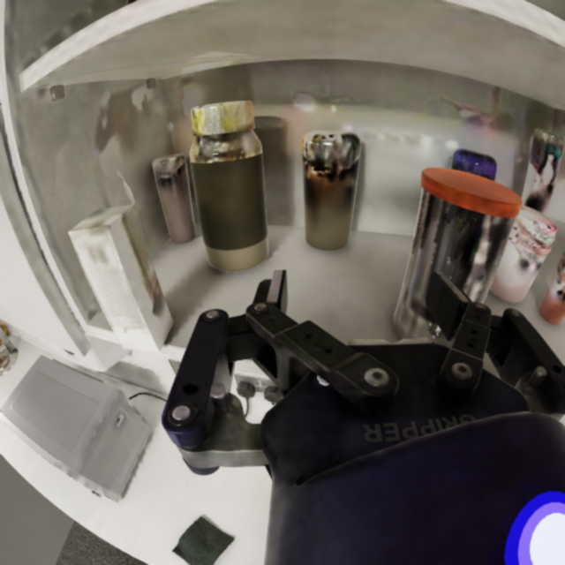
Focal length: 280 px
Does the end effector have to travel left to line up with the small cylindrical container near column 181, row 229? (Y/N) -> Y
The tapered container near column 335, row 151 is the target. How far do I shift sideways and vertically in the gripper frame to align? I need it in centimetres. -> right: 0.1 centimeters and up: 7.3 centimeters
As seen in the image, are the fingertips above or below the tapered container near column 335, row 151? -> below
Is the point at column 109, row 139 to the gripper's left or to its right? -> left
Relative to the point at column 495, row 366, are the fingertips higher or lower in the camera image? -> higher
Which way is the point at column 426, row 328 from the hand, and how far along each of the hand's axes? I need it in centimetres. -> right: 6.7 centimeters, down: 4.9 centimeters and forward: 1.7 centimeters
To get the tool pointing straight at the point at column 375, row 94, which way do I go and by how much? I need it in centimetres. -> right: 5.7 centimeters and up: 15.3 centimeters
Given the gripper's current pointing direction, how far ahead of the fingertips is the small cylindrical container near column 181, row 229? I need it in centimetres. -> 19.9 centimeters
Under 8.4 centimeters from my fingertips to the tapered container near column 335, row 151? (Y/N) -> N
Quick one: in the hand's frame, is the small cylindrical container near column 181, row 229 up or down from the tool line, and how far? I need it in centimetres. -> down: 2.8 centimeters
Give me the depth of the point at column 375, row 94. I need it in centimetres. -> 27.8 centimeters
